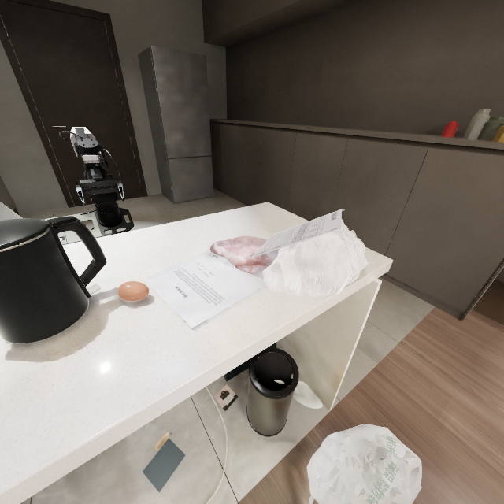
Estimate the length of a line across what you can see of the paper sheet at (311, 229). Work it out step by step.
True size: about 20.7 cm
Edges: (259, 248), (340, 219)
Apparent size = sqrt((340 - 259)^2 + (248 - 219)^2) = 86 px
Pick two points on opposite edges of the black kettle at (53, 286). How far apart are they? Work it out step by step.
True size: about 20.6 cm
Edges: (53, 218), (53, 335)
Apparent size = 335 - 218 = 117 px
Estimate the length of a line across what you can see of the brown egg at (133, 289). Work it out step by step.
True size: about 4.2 cm
Edges: (133, 281), (133, 301)
Apparent size = 301 - 281 = 20 px
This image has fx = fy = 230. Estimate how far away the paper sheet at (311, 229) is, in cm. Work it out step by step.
Depth = focal length * true size / apparent size = 230 * 20.7 / 86 = 55.4 cm
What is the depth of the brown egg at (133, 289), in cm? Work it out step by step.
Depth = focal length * true size / apparent size = 230 * 4.2 / 20 = 48.3 cm
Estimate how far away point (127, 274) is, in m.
0.567
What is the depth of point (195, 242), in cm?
71.9
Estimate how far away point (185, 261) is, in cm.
62.6
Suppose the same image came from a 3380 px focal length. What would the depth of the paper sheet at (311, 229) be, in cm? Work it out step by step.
Depth = focal length * true size / apparent size = 3380 * 20.7 / 86 = 813.6 cm
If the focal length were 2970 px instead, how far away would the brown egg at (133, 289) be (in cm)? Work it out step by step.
Depth = focal length * true size / apparent size = 2970 * 4.2 / 20 = 623.7 cm
